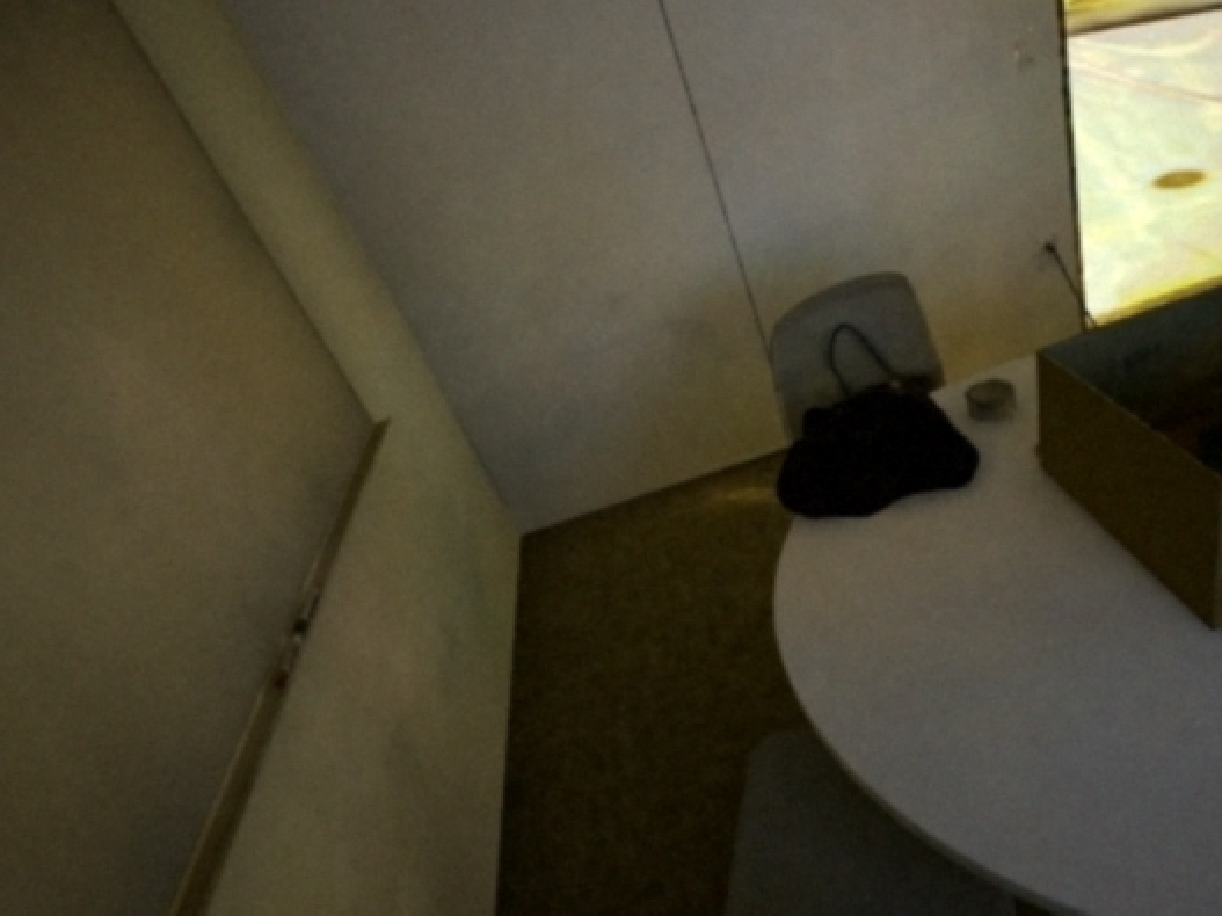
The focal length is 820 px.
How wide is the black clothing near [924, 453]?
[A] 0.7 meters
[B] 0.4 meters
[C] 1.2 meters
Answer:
[B] 0.4 meters
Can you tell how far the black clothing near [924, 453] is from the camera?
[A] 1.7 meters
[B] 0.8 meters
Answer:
[A] 1.7 meters
